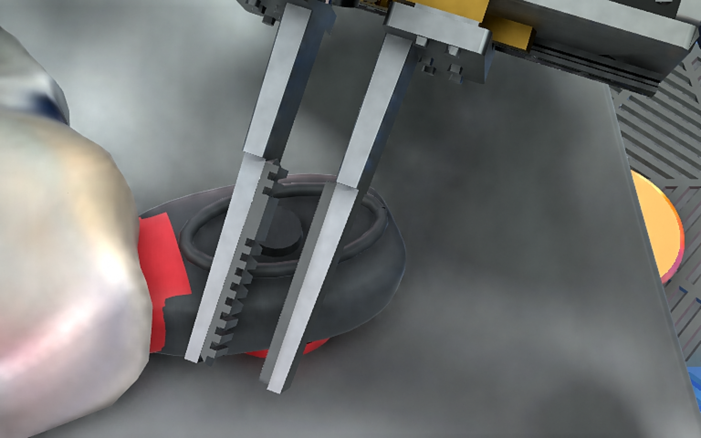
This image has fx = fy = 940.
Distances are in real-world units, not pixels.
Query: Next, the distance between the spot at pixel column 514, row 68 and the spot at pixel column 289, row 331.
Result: Approximately 19.4cm
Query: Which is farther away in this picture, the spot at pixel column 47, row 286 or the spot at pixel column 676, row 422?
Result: The spot at pixel column 676, row 422
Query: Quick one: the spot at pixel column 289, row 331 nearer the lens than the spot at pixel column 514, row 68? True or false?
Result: True
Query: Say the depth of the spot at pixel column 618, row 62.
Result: Approximately 24.2cm
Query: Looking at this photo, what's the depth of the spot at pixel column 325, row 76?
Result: Approximately 36.5cm
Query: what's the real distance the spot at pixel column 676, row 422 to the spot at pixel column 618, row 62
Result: Approximately 12.3cm
